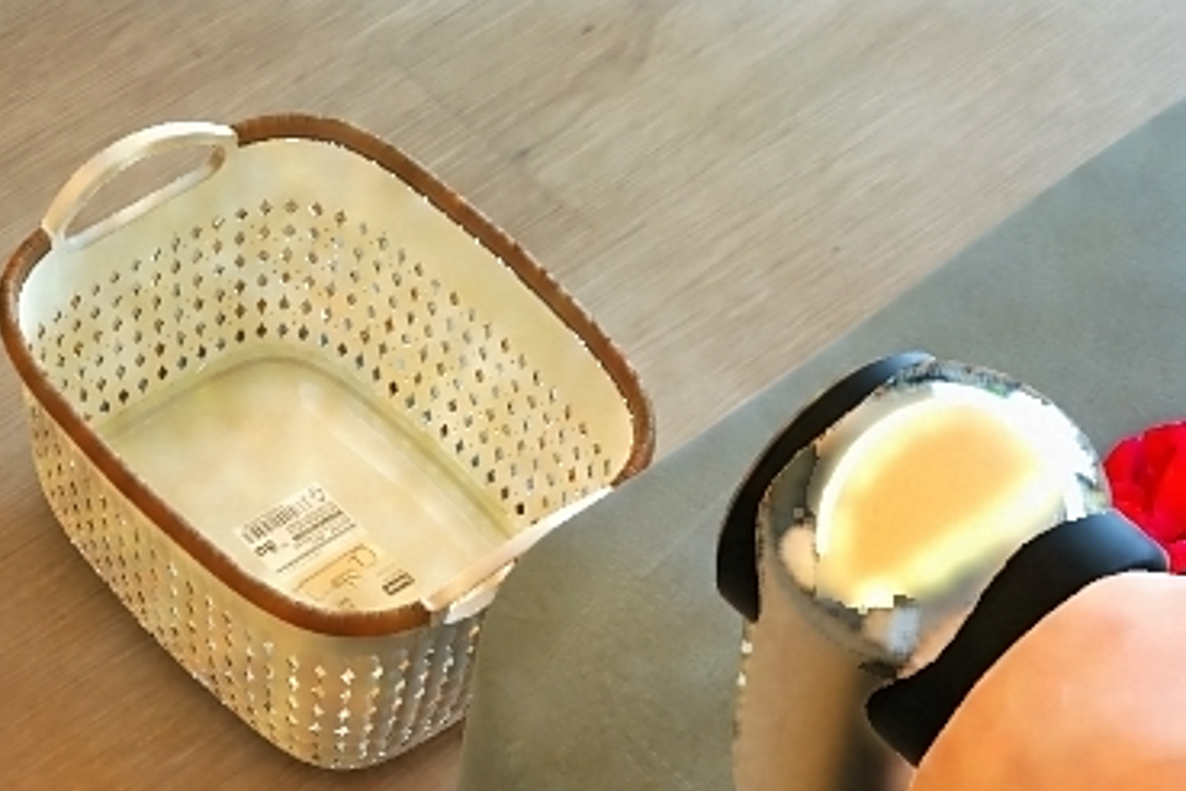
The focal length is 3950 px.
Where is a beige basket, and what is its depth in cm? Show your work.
Location: (339, 651)
Edges: (131, 610), (471, 202)
Size in pixels = √((471 - 131)² + (610 - 202)²) = 531 px
Physical size ≈ 25.4 cm
Depth = focal length × physical size / size in pixels = 3950 × 25.4 / 531 = 188.9 cm
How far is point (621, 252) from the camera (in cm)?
208.6
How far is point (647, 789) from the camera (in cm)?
148.2
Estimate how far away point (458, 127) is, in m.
2.131
